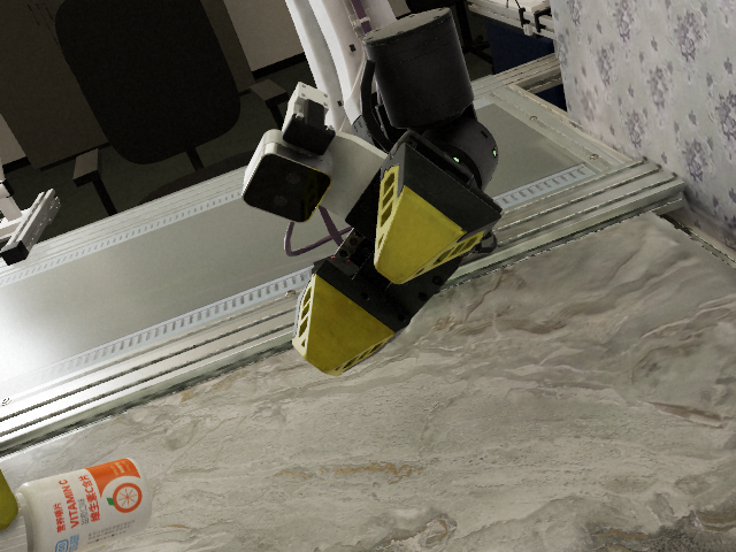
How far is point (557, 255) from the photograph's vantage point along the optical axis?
69.0 cm

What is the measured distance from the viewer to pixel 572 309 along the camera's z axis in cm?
61.1

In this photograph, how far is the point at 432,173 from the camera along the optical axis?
325mm

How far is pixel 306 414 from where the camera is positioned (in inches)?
23.68

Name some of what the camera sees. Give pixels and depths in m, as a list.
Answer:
- white pill bottle (113,498): 0.367 m

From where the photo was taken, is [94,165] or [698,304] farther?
[94,165]

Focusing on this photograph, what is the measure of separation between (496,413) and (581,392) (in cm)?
6.7

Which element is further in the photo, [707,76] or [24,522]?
[707,76]

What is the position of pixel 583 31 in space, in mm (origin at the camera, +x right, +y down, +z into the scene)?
(265, -300, 837)

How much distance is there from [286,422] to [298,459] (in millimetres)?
50

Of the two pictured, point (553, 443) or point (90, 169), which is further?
point (90, 169)

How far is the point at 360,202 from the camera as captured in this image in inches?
15.22

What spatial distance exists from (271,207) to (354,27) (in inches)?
6.96

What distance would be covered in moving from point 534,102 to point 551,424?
0.717m

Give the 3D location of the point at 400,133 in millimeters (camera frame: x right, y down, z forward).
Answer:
(23, -101, 483)

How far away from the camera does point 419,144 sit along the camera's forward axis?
349mm

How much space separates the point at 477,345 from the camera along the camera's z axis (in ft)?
1.998

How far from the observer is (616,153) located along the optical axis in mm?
843
